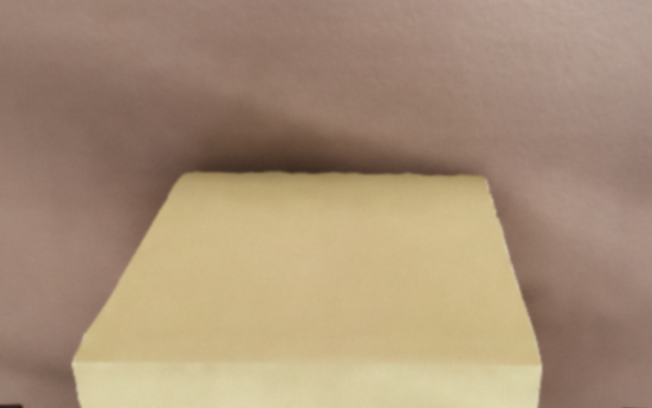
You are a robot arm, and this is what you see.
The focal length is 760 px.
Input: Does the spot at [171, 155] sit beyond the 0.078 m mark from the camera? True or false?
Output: True
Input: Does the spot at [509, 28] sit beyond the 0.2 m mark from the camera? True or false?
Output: False
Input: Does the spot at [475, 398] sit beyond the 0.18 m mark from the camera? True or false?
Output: False
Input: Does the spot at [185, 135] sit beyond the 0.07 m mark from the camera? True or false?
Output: True
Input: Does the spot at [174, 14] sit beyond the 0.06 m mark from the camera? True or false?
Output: True
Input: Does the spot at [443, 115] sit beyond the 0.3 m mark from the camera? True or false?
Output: False
